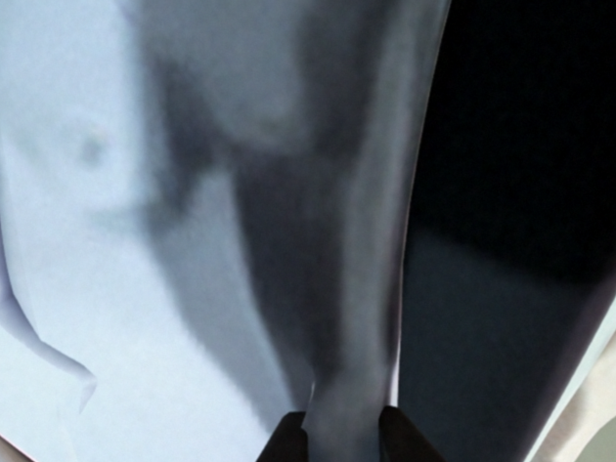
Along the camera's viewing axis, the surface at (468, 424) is 181 mm out.
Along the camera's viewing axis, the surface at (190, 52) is 124 mm out.
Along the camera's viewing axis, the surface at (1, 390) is 196 mm out.
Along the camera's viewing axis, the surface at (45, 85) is 146 mm out.
